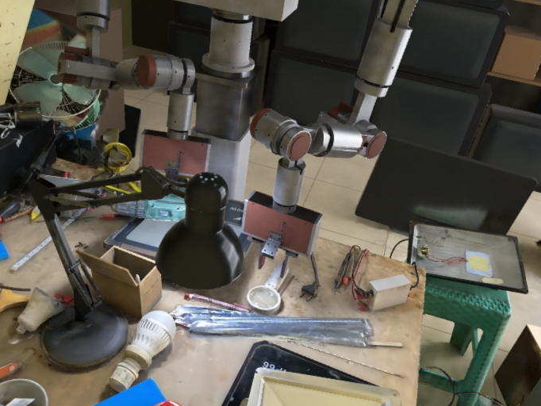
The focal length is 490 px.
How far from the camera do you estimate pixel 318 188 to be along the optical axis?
2.860 meters

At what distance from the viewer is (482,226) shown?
2.423 m

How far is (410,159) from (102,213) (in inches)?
63.74

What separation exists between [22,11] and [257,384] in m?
2.104

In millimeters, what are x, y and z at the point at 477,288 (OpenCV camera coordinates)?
(647, 267, 1543)

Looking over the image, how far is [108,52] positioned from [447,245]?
6.544ft

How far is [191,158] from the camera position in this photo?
1086 millimetres

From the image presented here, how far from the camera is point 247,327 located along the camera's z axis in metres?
0.986

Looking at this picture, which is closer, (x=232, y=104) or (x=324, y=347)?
(x=324, y=347)

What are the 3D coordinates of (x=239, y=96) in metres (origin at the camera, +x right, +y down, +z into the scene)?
(-0.077, -0.271, 1.234)

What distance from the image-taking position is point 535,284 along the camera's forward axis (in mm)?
2389

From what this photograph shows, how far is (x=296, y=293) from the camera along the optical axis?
1.107 metres

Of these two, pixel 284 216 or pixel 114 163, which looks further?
pixel 114 163

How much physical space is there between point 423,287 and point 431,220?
4.526 ft

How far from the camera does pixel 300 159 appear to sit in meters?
0.908

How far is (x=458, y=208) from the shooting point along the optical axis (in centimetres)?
242.2
